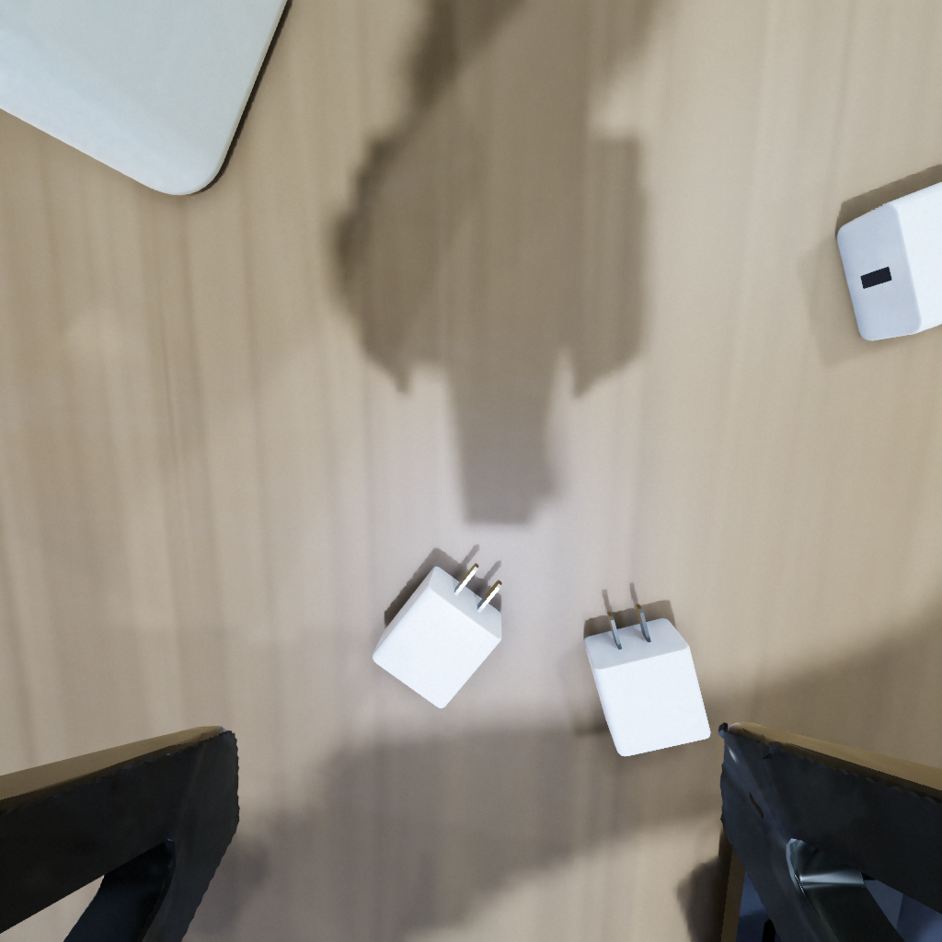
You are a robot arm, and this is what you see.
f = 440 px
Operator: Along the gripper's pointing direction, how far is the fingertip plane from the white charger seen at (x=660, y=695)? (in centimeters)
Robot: 12.2cm
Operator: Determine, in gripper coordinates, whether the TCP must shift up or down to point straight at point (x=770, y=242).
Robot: up
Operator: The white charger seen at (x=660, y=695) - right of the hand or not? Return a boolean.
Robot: true
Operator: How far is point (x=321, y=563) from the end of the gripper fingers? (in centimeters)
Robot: 16.5cm
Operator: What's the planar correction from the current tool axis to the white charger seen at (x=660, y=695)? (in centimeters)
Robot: 7.8cm to the right, 5.1cm down
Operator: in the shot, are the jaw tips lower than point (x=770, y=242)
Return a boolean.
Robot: true
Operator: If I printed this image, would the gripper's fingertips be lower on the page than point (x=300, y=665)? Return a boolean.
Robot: true
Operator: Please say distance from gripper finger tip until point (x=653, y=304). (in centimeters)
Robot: 18.1cm
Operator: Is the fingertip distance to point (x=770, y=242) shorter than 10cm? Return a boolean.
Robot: false
